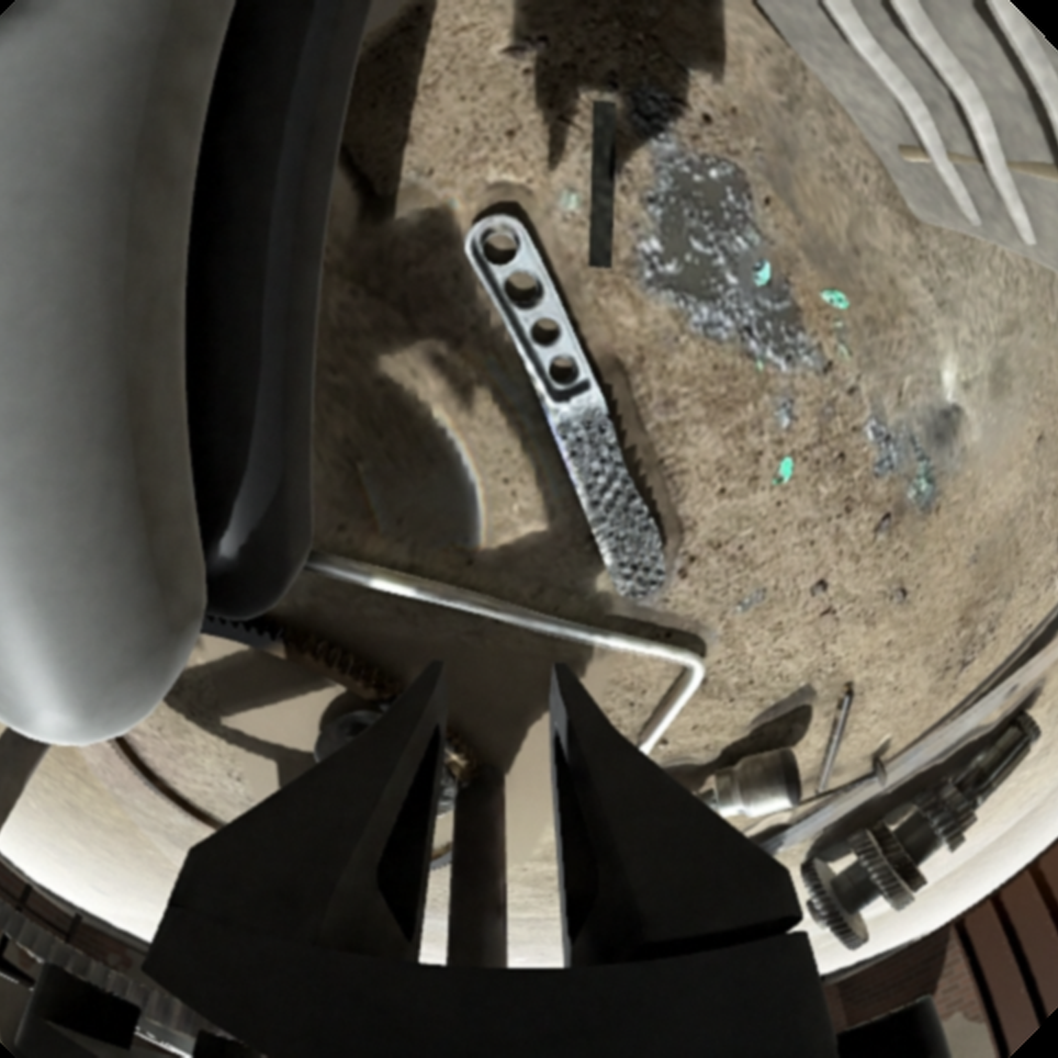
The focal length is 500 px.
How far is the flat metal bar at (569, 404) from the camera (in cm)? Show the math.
Physical span ~ 2.9 cm
Edge pixels: (545, 415), (600, 391)
Apparent span = sqrt((600 - 545)**2 + (415 - 391)**2) = 60 px
Depth = focal length * physical span / apparent span = 500 * 2.9 / 60 = 24.2 cm
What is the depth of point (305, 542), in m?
0.188
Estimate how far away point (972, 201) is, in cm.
11.6
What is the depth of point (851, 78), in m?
0.116
